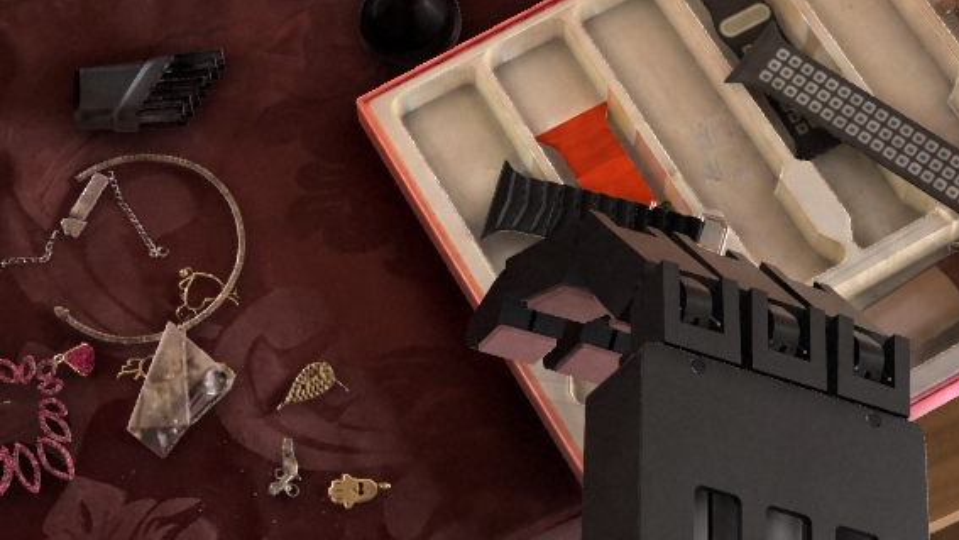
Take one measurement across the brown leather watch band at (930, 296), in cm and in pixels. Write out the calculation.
Real size: about 2.6 cm
Edge pixels: (915, 275), (952, 326)
Size in pixels = sqrt((952 - 915)^2 + (326 - 275)^2) = 63 px
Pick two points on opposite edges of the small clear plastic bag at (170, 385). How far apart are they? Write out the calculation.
Real size: about 4.3 cm
Edge pixels: (129, 431), (202, 352)
Size in pixels = sqrt((202 - 129)^2 + (431 - 352)^2) = 108 px
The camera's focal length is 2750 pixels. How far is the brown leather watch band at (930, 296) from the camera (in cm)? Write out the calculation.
Distance = focal length * real size / size in pixels = 2750 * 2.6 / 63 = 113.5 cm
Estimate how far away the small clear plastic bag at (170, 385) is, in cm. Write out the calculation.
Distance = focal length * real size / size in pixels = 2750 * 4.3 / 108 = 109.5 cm
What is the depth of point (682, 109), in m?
1.159
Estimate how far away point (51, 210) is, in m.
1.144
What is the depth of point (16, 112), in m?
1.164
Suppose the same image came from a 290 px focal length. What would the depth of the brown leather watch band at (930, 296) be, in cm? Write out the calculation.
Distance = focal length * real size / size in pixels = 290 * 2.6 / 63 = 12.0 cm
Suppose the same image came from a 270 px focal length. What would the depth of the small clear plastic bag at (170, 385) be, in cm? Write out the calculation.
Distance = focal length * real size / size in pixels = 270 * 4.3 / 108 = 10.8 cm
